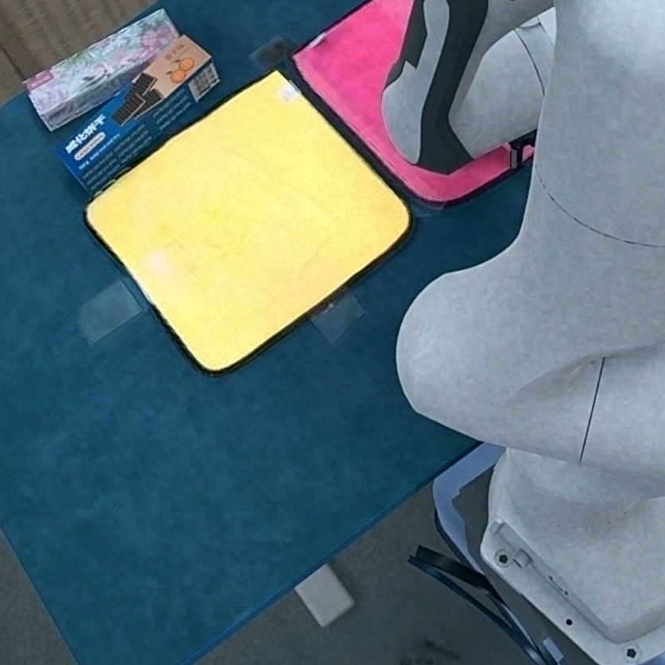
[request] I want to know how far the yellow towel at x=236, y=208 is from the camera. Give it in inches.
[reply] 44.4
[request] How much is the distance from point x=70, y=67 to the yellow towel at x=236, y=208? Give it in inches.
[reply] 11.3
[request] Is point x=158, y=42 or point x=654, y=232 the nearer one?
[reply] point x=654, y=232
[request] Would you say point x=18, y=195 or point x=274, y=469 is farther from the camera?
[reply] point x=18, y=195
[request] So how far away from us is point x=487, y=190 in this picture? Give it in inches.
[reply] 42.8
